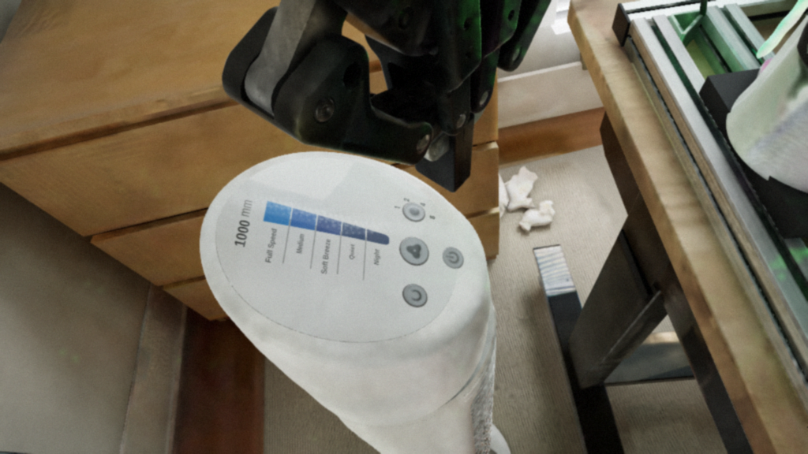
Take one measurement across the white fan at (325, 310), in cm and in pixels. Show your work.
Actual size ~ 12.2 cm
Edges: (232, 320), (490, 294)
Size in pixels = sqrt((490 - 232)**2 + (320 - 294)**2) = 259 px
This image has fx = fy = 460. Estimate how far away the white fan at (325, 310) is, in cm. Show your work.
Depth = focal length * actual size / size in pixels = 460 * 12.2 / 259 = 21.7 cm
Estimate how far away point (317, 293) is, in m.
0.20
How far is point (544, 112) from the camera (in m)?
1.51
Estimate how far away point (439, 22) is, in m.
0.11
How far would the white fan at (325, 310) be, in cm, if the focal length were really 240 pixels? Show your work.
Depth = focal length * actual size / size in pixels = 240 * 12.2 / 259 = 11.3 cm
